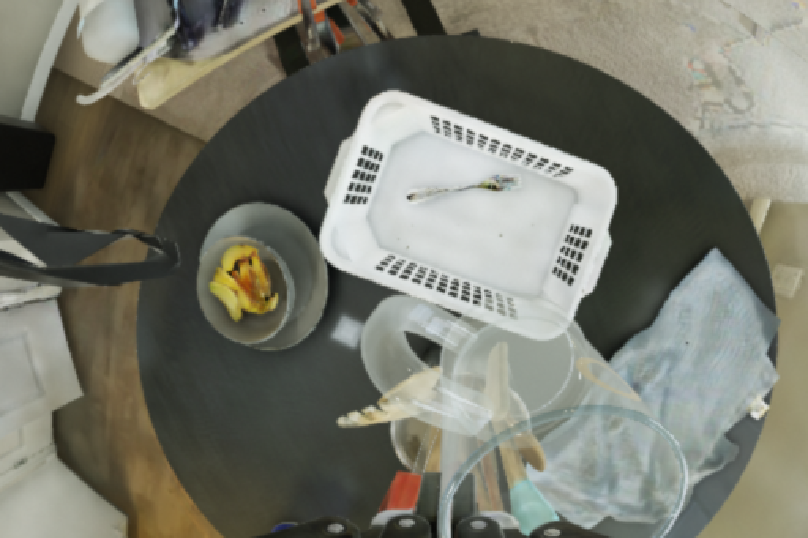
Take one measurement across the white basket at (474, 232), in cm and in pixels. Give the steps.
Real size ~ 29.9 cm
Opposite edges: (333, 166), (602, 264)
Size in the image = sqrt((602 - 333)**2 + (264 - 166)**2) = 286 px
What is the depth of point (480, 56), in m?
0.547
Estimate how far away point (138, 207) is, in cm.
132.1
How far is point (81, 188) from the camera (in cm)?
131.9
